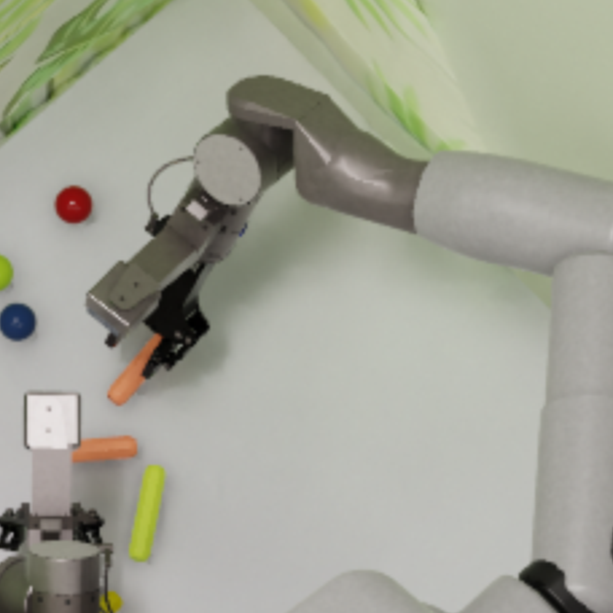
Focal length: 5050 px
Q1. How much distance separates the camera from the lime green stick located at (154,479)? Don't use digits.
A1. fourteen feet

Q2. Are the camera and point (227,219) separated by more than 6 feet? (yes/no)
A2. yes

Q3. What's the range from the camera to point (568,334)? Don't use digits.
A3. thirteen feet

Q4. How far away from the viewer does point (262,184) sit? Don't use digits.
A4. fourteen feet

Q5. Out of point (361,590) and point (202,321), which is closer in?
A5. point (361,590)

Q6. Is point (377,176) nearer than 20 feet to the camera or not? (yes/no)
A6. yes

